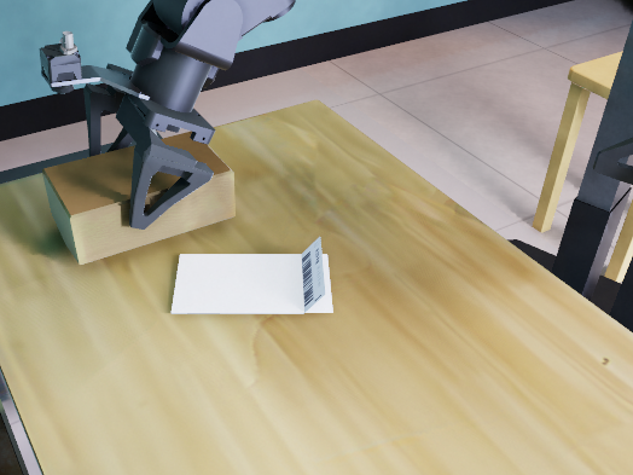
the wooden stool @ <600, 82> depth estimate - 168 centimetres
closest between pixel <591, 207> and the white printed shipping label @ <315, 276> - the white printed shipping label @ <315, 276>
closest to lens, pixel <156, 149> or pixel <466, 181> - pixel <156, 149>
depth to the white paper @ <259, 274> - 63 centimetres
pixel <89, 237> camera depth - 61 centimetres
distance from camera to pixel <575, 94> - 176 centimetres
